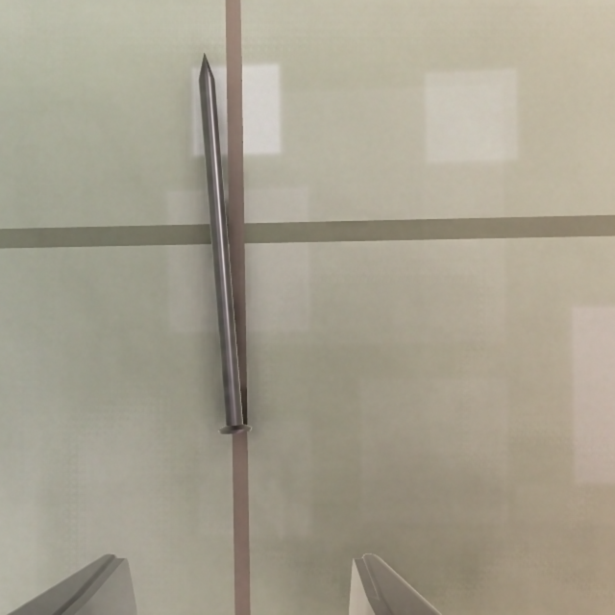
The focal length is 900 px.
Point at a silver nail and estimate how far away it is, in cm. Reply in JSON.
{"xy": [210, 136], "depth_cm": 17.5}
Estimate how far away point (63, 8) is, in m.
0.182
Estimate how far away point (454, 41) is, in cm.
17.4
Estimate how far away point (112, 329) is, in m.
0.181
